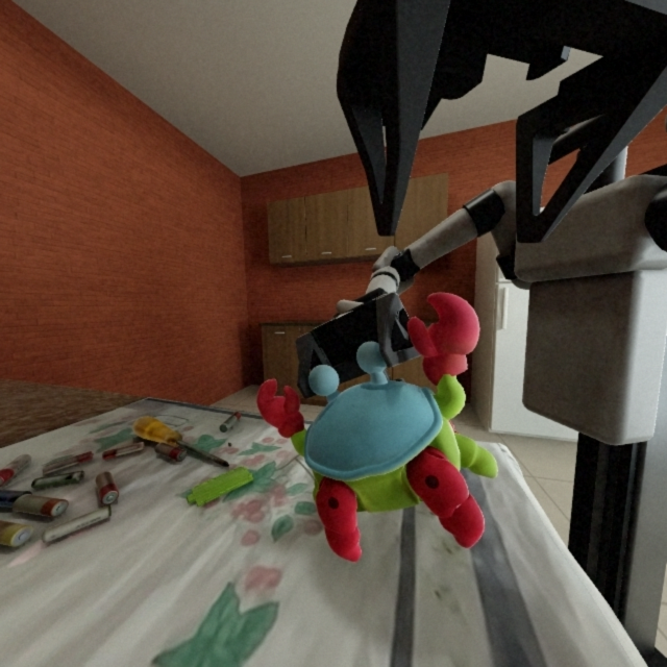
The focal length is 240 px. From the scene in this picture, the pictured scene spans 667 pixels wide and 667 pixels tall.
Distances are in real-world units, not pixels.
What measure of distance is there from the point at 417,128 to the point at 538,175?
10.2 centimetres

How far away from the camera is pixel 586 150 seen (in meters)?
0.116

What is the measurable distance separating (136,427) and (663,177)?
0.836 metres

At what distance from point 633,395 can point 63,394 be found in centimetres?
114.7

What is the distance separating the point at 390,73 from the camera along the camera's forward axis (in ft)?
0.268

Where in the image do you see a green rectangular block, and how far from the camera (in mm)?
(232, 482), 273 mm

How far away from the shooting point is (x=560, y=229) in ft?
1.372

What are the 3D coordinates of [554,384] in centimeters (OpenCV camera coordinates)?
(42.5, 9.7, 46.4)

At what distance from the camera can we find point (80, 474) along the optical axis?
0.284m

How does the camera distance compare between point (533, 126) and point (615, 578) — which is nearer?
point (533, 126)

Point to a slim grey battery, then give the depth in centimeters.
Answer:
(101, 513), 22.8 centimeters

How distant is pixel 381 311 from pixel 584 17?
6.39 inches

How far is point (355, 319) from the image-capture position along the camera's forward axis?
24.6cm

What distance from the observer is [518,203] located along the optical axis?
14.8cm

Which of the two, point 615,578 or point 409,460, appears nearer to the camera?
point 409,460

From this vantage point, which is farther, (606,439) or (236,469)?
(606,439)

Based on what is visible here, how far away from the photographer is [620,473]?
462 mm

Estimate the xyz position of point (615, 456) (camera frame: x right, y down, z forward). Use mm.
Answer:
(559, 245, 480)

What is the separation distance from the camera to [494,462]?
0.169 m
